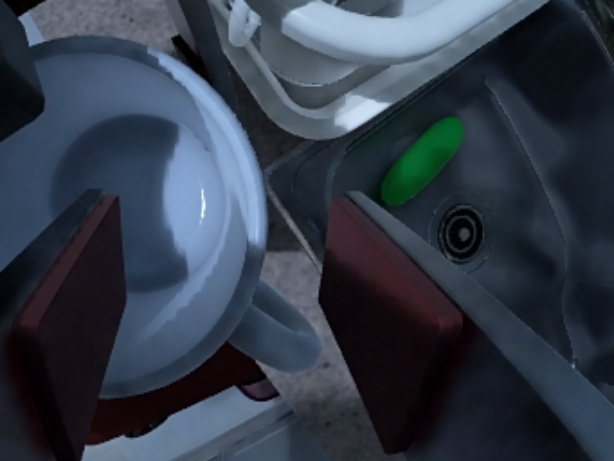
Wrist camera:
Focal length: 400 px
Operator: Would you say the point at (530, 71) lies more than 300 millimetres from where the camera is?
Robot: Yes
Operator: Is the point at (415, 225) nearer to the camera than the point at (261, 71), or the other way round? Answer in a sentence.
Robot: Of the point at (261, 71) and the point at (415, 225), the camera is closer to the point at (261, 71).
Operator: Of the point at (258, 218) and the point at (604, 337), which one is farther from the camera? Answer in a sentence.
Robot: From the camera's viewpoint, the farther of the point at (604, 337) and the point at (258, 218) is the point at (604, 337).
